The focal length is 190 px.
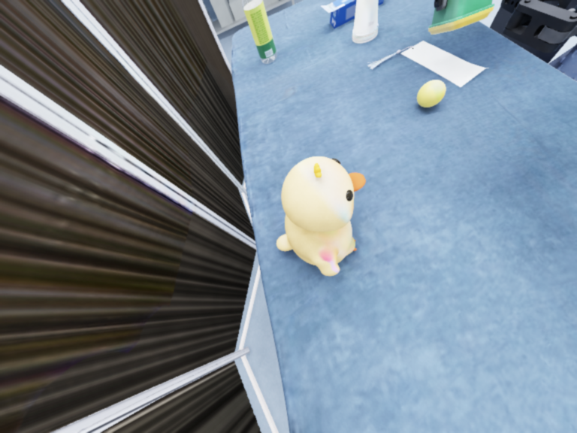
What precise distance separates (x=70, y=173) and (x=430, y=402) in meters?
0.662

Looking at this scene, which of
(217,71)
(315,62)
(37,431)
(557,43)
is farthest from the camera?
(217,71)

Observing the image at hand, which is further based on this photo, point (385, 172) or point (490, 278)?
point (385, 172)

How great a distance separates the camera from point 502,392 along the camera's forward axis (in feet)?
0.746

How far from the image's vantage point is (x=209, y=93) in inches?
39.95

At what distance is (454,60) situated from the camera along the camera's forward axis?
0.456 metres

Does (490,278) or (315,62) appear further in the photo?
(315,62)

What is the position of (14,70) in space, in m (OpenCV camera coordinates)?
(-0.429, -0.229, 0.295)

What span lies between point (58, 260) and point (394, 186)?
63.1 centimetres

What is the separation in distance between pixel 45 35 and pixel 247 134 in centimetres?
43.3

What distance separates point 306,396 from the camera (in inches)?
10.82

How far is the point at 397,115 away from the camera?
17.20 inches

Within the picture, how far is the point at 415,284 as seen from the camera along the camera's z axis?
0.967 ft

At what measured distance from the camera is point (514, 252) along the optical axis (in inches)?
10.96

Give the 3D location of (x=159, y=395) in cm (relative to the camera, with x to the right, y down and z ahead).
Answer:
(-35.1, 48.6, 51.2)

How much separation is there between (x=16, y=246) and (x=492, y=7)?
89.5 centimetres

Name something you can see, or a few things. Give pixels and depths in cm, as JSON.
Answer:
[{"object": "clear bottle", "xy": [255, 15], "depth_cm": 56.6}, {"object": "yellow ball", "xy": [425, 93], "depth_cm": 39.3}, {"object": "white bookmark", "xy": [463, 71], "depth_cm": 43.7}, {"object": "yellow toy", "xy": [309, 235], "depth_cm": 25.8}]

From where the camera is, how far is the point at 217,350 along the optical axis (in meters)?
0.772
